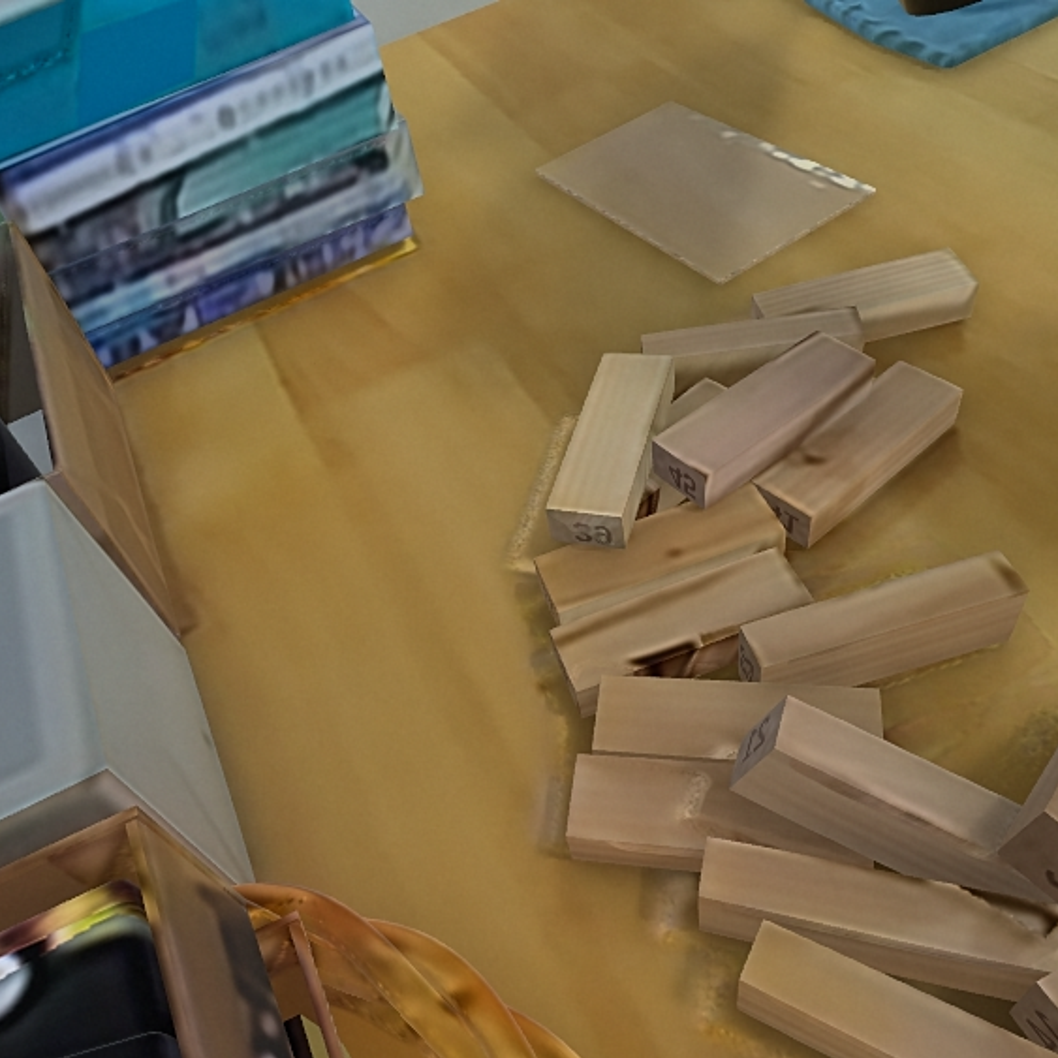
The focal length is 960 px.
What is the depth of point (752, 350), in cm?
29.5
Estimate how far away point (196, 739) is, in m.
0.254
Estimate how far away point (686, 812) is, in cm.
21.7
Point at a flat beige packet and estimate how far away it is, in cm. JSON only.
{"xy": [726, 198], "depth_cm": 37.9}
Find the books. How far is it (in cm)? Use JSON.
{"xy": [170, 155], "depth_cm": 33.5}
